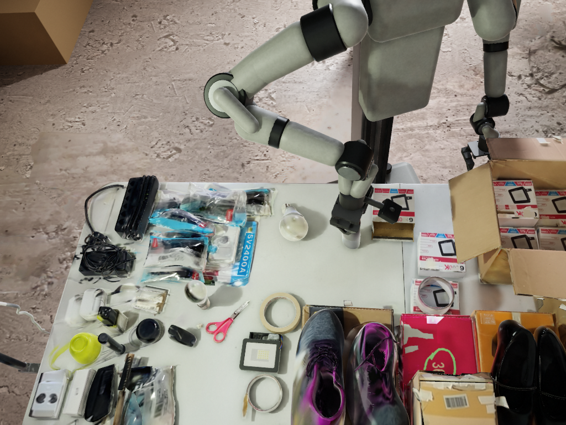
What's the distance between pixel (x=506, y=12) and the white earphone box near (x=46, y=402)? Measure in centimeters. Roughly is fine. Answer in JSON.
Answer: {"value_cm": 131}
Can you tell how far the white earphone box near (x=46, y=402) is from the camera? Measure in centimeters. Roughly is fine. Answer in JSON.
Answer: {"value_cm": 114}
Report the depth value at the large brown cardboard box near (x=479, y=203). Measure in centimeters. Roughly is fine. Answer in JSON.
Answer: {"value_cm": 112}
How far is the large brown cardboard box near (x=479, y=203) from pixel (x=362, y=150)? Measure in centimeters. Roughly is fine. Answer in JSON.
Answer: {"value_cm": 34}
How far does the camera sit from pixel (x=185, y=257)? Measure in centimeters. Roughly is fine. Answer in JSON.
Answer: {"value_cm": 124}
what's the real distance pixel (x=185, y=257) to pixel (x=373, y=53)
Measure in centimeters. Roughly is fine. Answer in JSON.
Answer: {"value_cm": 65}
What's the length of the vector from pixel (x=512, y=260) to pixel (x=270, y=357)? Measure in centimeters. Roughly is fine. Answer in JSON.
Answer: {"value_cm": 56}
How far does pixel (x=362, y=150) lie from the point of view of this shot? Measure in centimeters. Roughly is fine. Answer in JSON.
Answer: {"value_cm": 96}
